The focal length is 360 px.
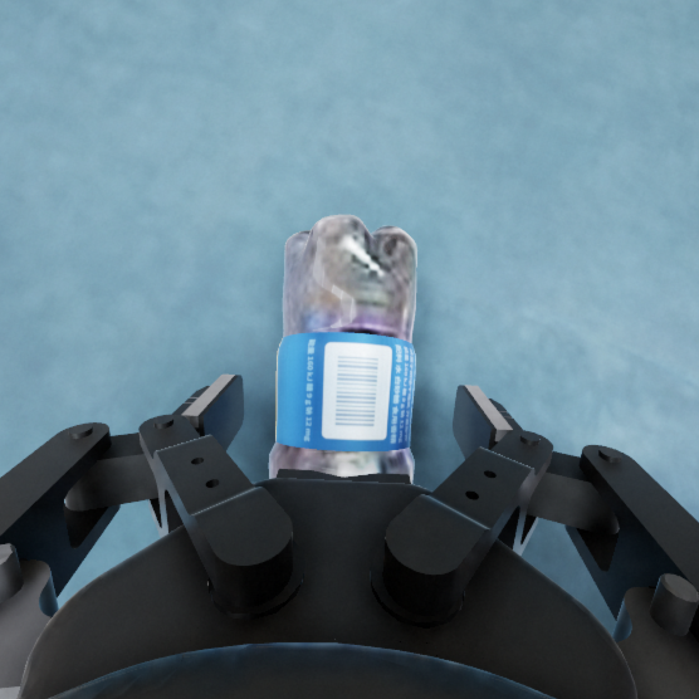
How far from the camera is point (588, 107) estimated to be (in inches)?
8.08

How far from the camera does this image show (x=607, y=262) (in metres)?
0.192

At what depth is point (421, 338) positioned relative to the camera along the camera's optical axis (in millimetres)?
186

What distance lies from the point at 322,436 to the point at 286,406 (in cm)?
1.9

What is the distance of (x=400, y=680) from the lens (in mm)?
23

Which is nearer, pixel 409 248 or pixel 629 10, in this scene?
pixel 409 248

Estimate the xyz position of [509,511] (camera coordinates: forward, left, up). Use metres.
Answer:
(0.070, -0.031, -0.031)

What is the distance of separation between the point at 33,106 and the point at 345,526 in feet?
0.932

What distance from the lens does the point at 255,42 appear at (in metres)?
0.211

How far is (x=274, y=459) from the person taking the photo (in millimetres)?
133

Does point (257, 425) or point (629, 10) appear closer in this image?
point (257, 425)

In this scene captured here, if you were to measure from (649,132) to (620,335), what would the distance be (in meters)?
0.124

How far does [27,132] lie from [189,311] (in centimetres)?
14.3

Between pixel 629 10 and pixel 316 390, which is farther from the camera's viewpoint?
pixel 629 10

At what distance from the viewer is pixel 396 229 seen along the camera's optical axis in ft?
0.460

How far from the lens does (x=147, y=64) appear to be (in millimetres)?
209

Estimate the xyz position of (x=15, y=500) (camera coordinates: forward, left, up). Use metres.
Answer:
(0.072, 0.064, -0.029)
